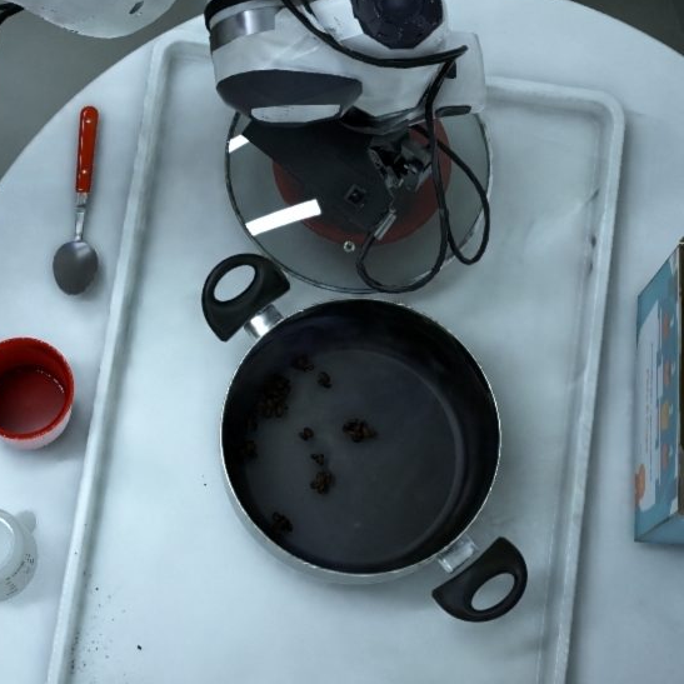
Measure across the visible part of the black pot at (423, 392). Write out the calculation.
Physical span: about 25.6 cm
Opposite edges: (343, 297), (376, 582)
Span in the image = sqrt((376 - 343)^2 + (582 - 297)^2) = 287 px
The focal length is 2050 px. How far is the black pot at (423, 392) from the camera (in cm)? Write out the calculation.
Depth = focal length * physical span / span in the image = 2050 * 25.6 / 287 = 182.9 cm
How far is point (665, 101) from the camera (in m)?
1.95
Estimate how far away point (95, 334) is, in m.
1.89
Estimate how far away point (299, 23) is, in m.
1.52
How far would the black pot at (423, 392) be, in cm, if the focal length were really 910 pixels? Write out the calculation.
Depth = focal length * physical span / span in the image = 910 * 25.6 / 287 = 81.2 cm
